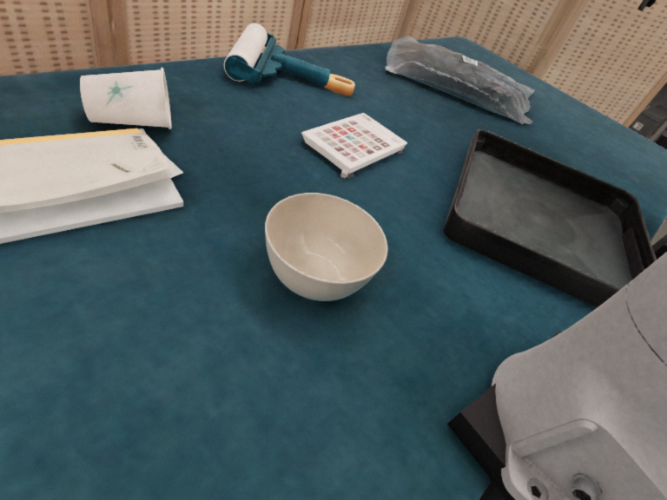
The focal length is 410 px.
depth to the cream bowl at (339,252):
44 cm
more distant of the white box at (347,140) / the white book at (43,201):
the white box
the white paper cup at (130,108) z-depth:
48 cm
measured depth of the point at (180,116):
56 cm
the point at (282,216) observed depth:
41 cm
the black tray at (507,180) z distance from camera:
67 cm
